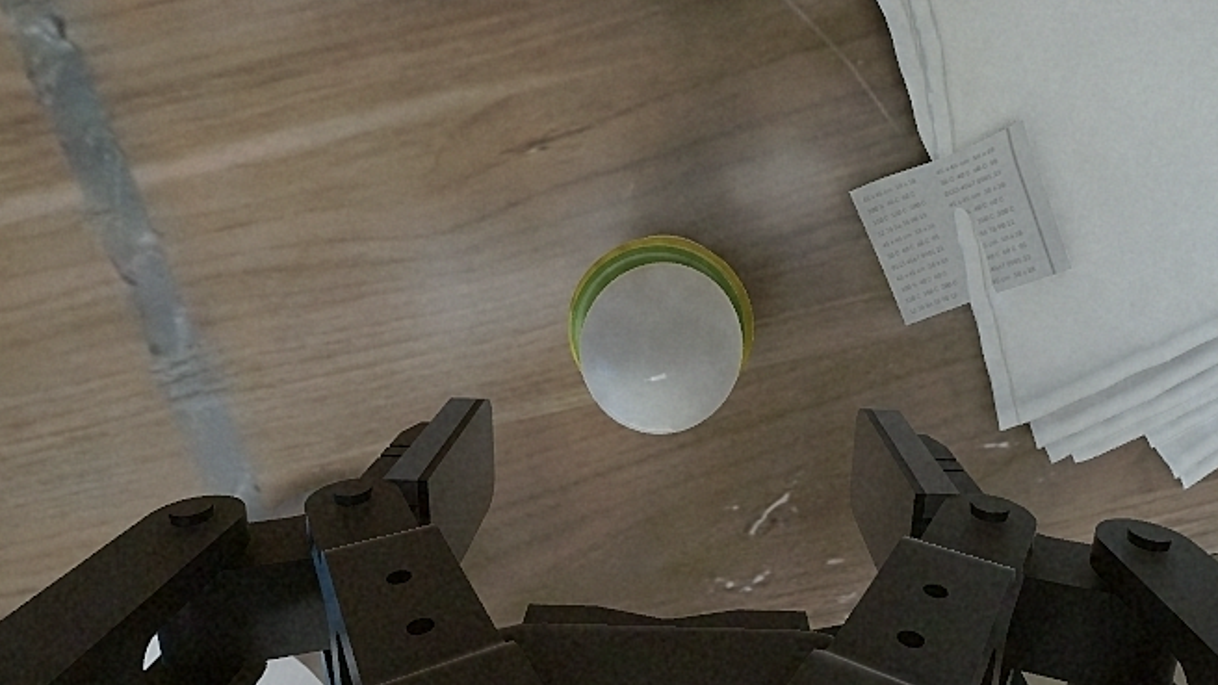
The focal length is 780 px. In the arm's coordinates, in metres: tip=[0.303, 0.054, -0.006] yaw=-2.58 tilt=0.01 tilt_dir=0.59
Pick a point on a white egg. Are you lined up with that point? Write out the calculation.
White egg: pixel (667, 346)
Going straight down, the gripper lands at: (677, 380)
Offset right in the image ≈ -0.003 m
Offset up in the image ≈ 0.008 m
Image right, in the arm's axes = (cos(yaw), sin(yaw)) = (cos(-2.58), sin(-2.58)) = (-0.846, -0.533)
Image up, in the arm's axes = (-sin(yaw), cos(yaw)) = (0.533, -0.846)
Move = offset right * image right + offset up * image up = -0.003 * (-0.846, -0.533) + 0.008 * (0.533, -0.846) = (0.007, -0.005) m
Goal = tip + move = (0.303, 0.054) + (0.007, -0.005) = (0.310, 0.049) m
Length of the move = sqrt(0.007^2 + (-0.005)^2) = 0.009 m
Lined up (within 0.02 m)? 0.009 < 0.02, so yes
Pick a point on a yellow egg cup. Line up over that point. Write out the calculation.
Yellow egg cup: pixel (699, 251)
Going straight down, the gripper lands at: (677, 380)
Offset right in the image ≈ 0.005 m
Offset up in the image ≈ 0.024 m
Image right, in the arm's axes = (cos(yaw), sin(yaw)) = (cos(-2.58), sin(-2.58)) = (-0.846, -0.533)
Image up, in the arm's axes = (-sin(yaw), cos(yaw)) = (0.533, -0.846)
Move = offset right * image right + offset up * image up = 0.005 * (-0.846, -0.533) + 0.024 * (0.533, -0.846) = (0.009, -0.023) m
Goal = tip + move = (0.303, 0.054) + (0.009, -0.023) = (0.312, 0.031) m
Length of the move = sqrt(0.009^2 + (-0.023)^2) = 0.025 m
Already lined up (within 0.02 m)? 0.025 >= 0.02, so no
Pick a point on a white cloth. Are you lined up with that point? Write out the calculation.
White cloth: pixel (1131, 6)
Going straight down, the gripper lands at: (677, 380)
Offset right in the image ≈ 0.131 m
Offset up in the image ≈ 0.095 m
Image right, in the arm's axes = (cos(yaw), sin(yaw)) = (cos(-2.58), sin(-2.58)) = (-0.846, -0.533)
Image up, in the arm's axes = (-sin(yaw), cos(yaw)) = (0.533, -0.846)
Move = offset right * image right + offset up * image up = 0.131 * (-0.846, -0.533) + 0.095 * (0.533, -0.846) = (-0.060, -0.150) m
Goal = tip + move = (0.303, 0.054) + (-0.060, -0.150) = (0.243, -0.096) m
Length of the move = sqrt((-0.060)^2 + (-0.150)^2) = 0.162 m
Lined up (within 0.02 m)? 0.162 >= 0.02, so no
